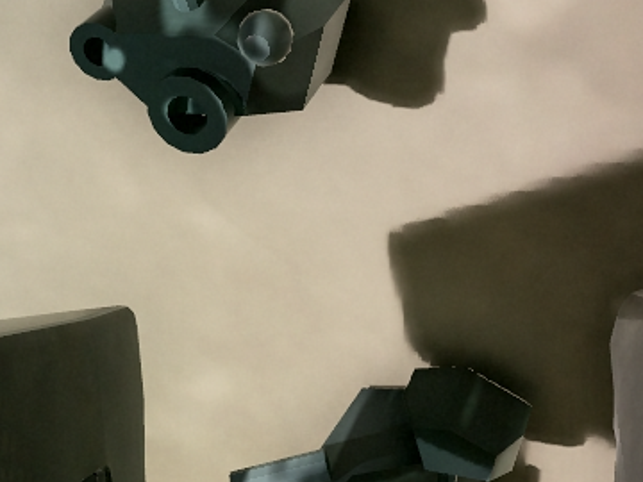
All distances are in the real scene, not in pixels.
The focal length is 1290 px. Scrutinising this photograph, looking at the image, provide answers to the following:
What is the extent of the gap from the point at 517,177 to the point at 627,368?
18 mm

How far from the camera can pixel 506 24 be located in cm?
9.3

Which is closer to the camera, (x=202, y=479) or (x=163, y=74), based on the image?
(x=163, y=74)

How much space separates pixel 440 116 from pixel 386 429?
0.091 feet

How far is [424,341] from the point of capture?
0.111 m

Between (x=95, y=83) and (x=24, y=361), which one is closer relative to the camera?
(x=24, y=361)

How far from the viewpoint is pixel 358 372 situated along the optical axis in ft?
0.379

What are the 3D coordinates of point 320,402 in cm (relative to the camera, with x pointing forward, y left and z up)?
(11.9, 0.0, -1.5)

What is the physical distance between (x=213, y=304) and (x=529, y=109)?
0.036 m

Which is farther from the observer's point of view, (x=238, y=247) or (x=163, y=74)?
(x=238, y=247)

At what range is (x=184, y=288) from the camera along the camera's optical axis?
0.117 meters

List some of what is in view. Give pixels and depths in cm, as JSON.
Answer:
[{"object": "dark angular block", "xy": [399, 477], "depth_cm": 10.7}, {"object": "dark back block", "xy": [209, 58], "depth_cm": 8.7}]

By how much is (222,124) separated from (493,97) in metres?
0.022

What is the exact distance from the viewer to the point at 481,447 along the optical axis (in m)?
0.105

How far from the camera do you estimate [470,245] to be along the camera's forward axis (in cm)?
10.4

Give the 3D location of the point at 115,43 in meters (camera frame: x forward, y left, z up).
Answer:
(0.089, 0.014, 0.014)

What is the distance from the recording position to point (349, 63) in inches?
3.90

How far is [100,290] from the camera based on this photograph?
0.120 meters
